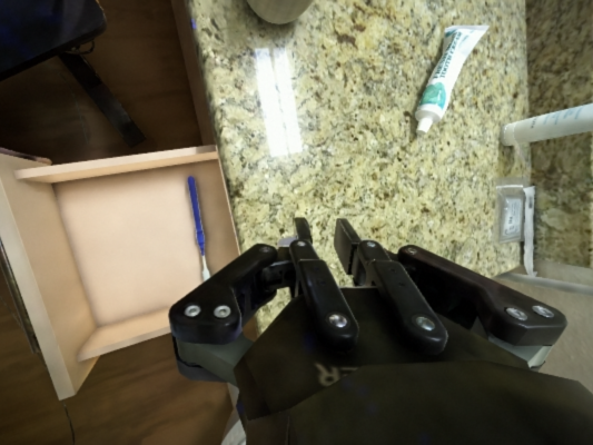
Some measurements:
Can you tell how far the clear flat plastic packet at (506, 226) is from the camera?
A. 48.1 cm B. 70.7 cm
A

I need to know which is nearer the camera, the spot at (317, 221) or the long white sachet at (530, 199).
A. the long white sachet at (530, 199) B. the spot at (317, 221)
B

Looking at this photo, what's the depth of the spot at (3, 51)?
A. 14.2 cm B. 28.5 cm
B

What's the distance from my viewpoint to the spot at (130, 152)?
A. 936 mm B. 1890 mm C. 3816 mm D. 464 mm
A

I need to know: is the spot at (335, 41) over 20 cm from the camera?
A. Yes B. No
A

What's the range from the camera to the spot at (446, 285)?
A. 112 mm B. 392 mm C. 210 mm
A

